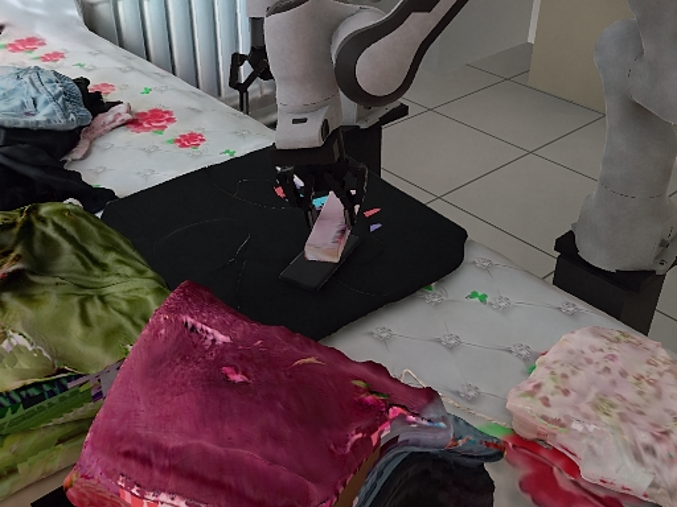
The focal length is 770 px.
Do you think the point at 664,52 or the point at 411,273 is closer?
the point at 664,52

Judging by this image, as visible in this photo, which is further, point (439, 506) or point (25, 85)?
point (25, 85)

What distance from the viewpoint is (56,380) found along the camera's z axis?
0.81 m

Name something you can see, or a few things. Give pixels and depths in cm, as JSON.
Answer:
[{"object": "light blue jeans", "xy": [35, 91], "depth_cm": 172.2}, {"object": "maroon garment", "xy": [222, 398], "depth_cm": 69.7}, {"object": "pink garment", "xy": [120, 114], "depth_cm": 181.4}, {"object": "long pink box", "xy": [331, 236], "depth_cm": 112.7}, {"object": "pink floral cloth", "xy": [578, 400], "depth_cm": 100.9}]

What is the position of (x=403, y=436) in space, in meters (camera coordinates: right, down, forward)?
(0.062, 0.173, 0.727)

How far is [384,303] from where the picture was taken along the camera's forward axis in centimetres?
125.0

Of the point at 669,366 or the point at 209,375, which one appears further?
the point at 669,366

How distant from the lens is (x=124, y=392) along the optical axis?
0.70 m

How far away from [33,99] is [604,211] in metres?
1.24

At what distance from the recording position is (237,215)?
4.741 feet

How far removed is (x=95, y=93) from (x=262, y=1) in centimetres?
84.4

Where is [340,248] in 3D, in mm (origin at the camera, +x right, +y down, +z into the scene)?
(3, -7, 1116)

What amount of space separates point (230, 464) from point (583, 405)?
1.765 ft

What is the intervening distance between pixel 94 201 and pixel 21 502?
0.76m

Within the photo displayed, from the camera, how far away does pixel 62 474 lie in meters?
0.88

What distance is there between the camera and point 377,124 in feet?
5.87

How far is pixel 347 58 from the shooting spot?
0.93 metres

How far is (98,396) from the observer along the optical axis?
868 millimetres
